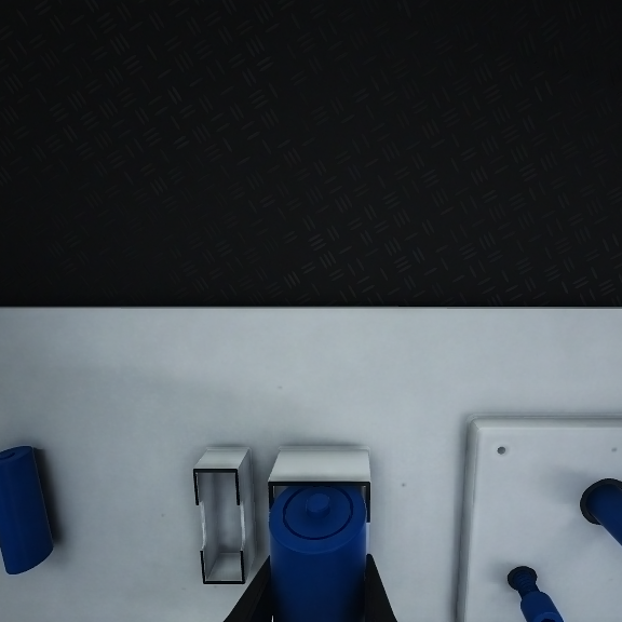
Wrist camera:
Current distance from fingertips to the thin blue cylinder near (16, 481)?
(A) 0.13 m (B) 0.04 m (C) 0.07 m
(A) 0.13 m
